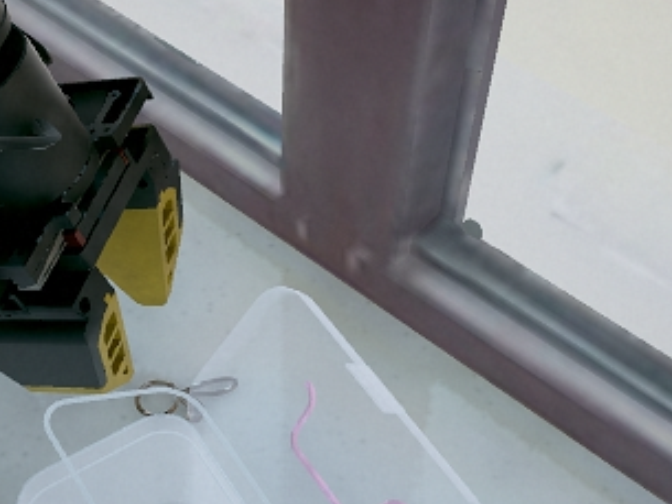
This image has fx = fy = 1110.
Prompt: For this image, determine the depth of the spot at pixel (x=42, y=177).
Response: 15 inches

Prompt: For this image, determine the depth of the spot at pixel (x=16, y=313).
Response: 16 inches

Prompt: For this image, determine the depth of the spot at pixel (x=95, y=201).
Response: 16 inches

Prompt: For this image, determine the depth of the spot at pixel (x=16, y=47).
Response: 15 inches

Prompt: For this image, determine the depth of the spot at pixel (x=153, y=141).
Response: 17 inches

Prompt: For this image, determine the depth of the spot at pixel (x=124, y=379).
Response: 18 inches

